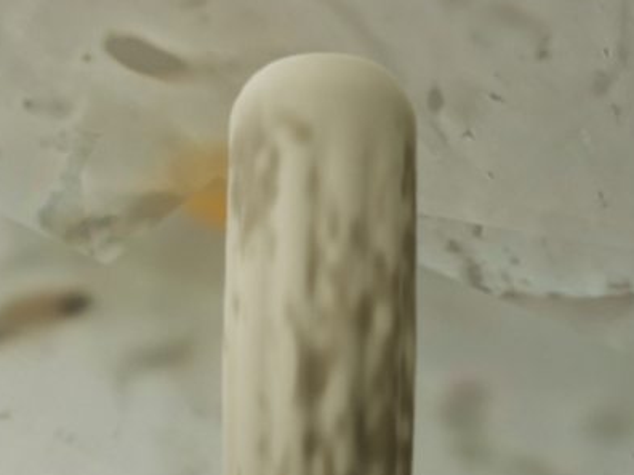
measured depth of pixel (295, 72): 103 millimeters
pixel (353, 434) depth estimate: 93 millimeters
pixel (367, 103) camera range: 102 millimeters
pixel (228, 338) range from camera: 101 millimeters
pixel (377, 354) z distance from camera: 96 millimeters
